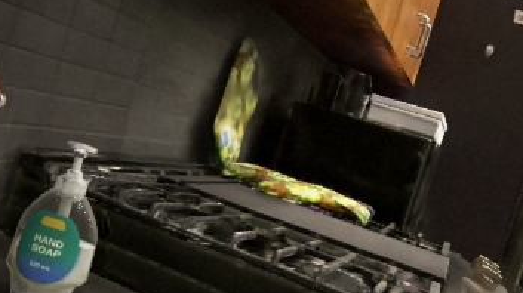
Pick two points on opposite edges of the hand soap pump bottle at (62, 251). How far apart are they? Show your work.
Physical size ≈ 8.2 cm
Edge pixels: (13, 238), (91, 260)
Size in pixels = √((91 − 13)² + (260 − 238)²) = 81 px
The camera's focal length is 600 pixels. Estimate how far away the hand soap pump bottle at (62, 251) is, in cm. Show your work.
Depth = focal length × physical size / size in pixels = 600 × 8.2 / 81 = 60.7 cm
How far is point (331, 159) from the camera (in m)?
1.49
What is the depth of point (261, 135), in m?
1.55
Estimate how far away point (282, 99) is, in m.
1.54
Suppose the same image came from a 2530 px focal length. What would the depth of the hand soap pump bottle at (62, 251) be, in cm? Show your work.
Depth = focal length × physical size / size in pixels = 2530 × 8.2 / 81 = 256.1 cm
